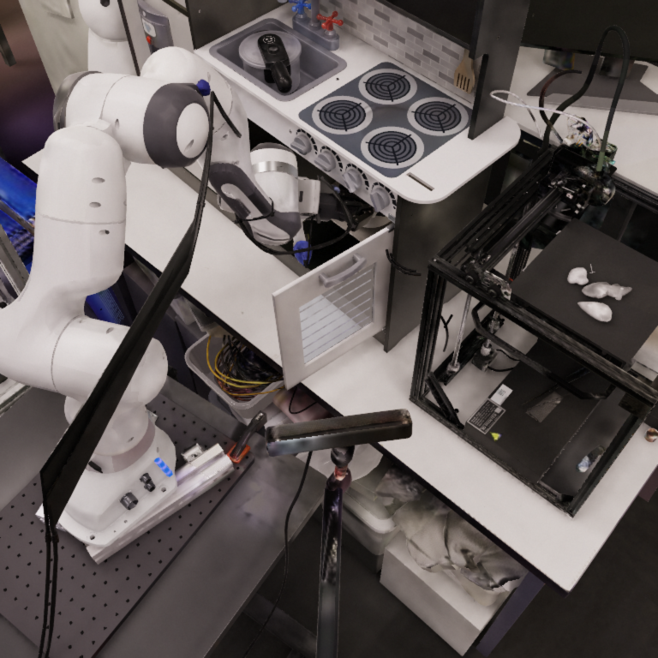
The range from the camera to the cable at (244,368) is two hundred four centimetres.
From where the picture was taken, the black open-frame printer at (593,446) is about one hundred fifty-two centimetres away.
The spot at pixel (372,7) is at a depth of one hundred forty-six centimetres.
